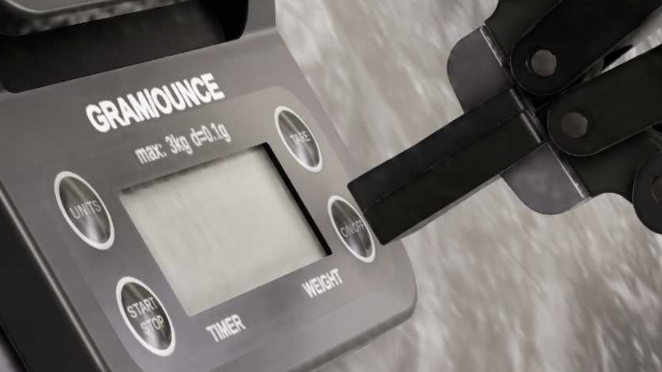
depth of the surface at (90, 350) - 45.9 cm.
depth of the surface at (103, 247) - 47.7 cm.
depth of the surface at (136, 130) - 50.8 cm.
depth of the surface at (202, 307) - 50.0 cm.
depth of the surface at (34, 358) - 46.2 cm.
